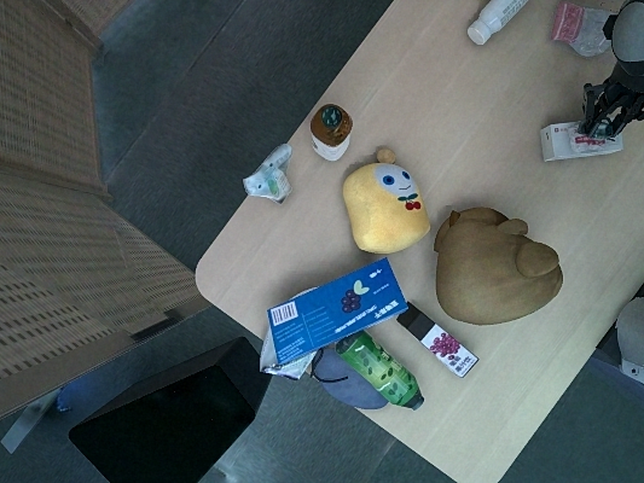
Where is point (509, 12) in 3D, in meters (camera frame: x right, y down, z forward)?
(0.337, -0.411, 0.896)

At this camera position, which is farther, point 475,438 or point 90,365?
point 475,438

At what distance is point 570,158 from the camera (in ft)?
3.07

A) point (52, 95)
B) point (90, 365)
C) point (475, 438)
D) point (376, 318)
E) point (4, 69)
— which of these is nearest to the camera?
point (90, 365)

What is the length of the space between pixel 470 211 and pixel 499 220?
0.05m

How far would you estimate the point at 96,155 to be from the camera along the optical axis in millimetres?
1629

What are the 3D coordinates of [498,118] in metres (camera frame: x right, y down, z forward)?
(0.332, -0.230, 0.938)

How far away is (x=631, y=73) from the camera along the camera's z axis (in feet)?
1.93

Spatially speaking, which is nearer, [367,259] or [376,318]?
[376,318]

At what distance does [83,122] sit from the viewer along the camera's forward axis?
5.104 feet

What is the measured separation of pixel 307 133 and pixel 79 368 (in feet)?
1.76

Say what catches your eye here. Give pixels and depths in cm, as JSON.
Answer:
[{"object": "blue box", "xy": [297, 329], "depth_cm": 85.0}, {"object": "brown plush toy", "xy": [486, 249], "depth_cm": 79.5}, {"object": "tea bottle", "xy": [330, 143], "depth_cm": 78.6}, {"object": "yellow plush toy", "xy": [393, 227], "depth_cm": 87.1}, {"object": "green container", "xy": [379, 377], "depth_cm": 87.6}, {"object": "white box", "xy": [556, 150], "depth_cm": 89.1}]

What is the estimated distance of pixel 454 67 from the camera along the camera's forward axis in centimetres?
94.0

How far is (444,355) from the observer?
88.9cm

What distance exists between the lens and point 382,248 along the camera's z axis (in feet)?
2.90

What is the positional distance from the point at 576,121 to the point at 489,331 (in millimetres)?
430

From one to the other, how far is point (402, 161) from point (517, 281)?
311 millimetres

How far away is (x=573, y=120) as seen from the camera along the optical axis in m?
0.94
